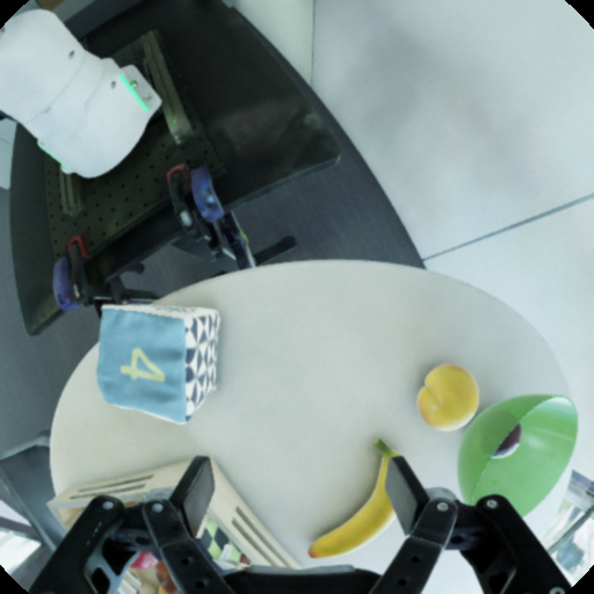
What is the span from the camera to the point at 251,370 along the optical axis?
25.0 cm

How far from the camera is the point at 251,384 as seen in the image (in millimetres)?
249

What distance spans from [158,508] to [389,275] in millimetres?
246

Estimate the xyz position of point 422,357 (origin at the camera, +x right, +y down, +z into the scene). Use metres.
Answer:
(0.124, 0.060, 0.247)

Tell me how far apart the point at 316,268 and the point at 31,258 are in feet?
1.624

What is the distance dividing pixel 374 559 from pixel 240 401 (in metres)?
0.298

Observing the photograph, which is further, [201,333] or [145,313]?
[201,333]

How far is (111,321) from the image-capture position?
170 mm

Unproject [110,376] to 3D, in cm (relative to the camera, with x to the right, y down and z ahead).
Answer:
(-13.9, 5.9, 16.7)

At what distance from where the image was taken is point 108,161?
27.2 cm

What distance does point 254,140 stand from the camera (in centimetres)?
32.7

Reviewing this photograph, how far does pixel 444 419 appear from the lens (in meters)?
0.194

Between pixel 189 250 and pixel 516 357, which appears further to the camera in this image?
pixel 189 250

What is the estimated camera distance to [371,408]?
247 millimetres

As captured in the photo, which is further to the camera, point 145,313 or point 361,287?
point 361,287

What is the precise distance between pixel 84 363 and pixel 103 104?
30.6cm

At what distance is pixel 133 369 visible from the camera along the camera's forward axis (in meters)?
0.167
